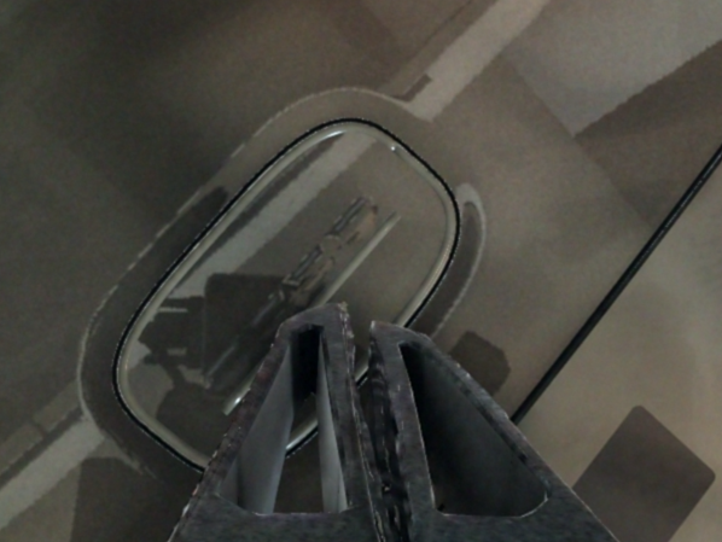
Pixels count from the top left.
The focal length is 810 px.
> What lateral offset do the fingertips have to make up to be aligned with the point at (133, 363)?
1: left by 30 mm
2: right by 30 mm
1
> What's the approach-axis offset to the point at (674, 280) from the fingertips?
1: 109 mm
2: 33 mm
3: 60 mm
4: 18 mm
4
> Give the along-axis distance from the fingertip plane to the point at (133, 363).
8 mm
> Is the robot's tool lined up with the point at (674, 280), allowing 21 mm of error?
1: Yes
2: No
2
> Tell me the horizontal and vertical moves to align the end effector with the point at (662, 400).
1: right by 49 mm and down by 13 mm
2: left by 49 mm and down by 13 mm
1
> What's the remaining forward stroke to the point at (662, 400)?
8 mm
